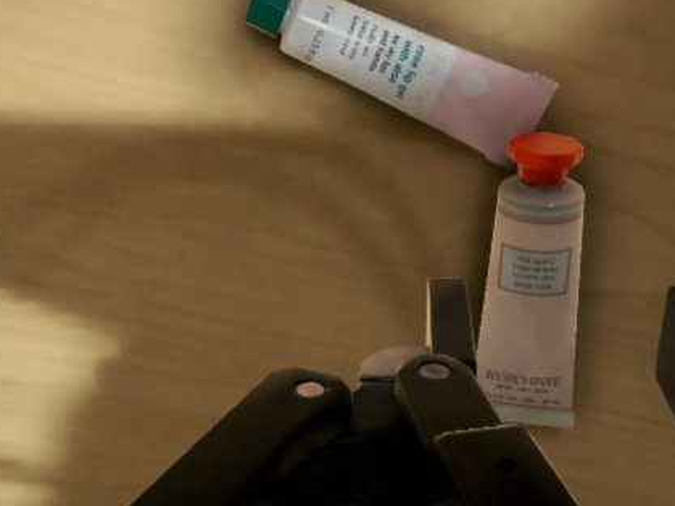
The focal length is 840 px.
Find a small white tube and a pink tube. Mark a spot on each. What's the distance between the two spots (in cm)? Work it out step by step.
Small white tube: pixel (306, 26), depth ≈ 18.0 cm
Pink tube: pixel (548, 271), depth ≈ 19.9 cm
Gap in the image plane ≈ 7.7 cm
Depth gap = 19.9 - 18.0 = 1.9 cm
Distance = sqrt(gap in the image plane^2 + depth gap^2) = sqrt(7.7^2 + 1.9^2) = 7.9 cm
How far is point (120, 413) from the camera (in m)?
0.236
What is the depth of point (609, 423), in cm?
23.5
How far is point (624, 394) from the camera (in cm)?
23.1
